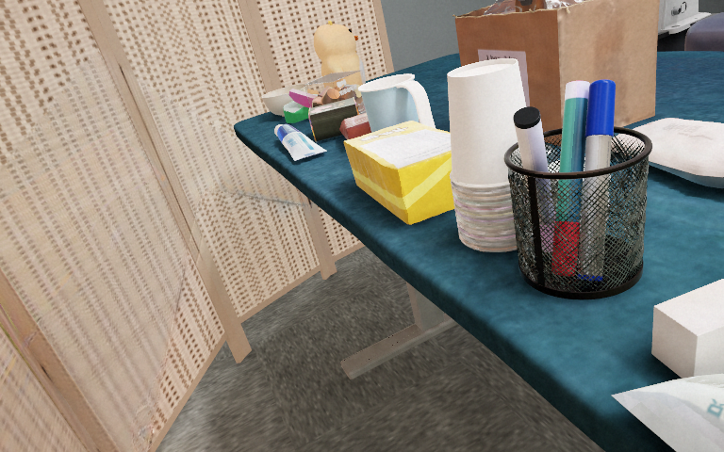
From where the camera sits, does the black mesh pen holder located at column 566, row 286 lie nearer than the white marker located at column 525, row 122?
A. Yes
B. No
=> B.
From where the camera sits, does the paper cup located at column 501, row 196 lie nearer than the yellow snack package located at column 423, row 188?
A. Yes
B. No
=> A.
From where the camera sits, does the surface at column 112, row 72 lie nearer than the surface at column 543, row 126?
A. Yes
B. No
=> B.
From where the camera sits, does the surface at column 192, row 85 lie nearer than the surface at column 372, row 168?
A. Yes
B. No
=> B.
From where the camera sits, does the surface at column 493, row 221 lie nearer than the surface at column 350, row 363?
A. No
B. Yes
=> B.
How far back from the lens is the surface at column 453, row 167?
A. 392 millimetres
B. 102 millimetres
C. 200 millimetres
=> A.
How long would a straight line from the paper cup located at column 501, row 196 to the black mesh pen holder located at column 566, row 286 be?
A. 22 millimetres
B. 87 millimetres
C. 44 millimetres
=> B.
